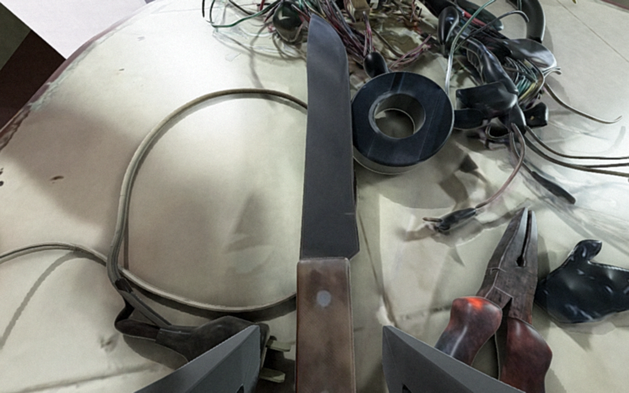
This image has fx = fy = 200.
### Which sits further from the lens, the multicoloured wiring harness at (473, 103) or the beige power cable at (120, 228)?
multicoloured wiring harness

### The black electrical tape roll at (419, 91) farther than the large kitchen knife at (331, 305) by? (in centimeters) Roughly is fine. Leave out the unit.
5

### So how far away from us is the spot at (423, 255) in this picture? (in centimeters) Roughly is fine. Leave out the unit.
12

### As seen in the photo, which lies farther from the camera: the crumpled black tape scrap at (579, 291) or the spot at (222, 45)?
spot at (222, 45)

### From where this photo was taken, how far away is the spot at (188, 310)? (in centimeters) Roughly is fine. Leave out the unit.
11

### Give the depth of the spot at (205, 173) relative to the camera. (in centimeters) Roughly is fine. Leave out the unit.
15

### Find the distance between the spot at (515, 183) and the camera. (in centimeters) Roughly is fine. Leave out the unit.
14

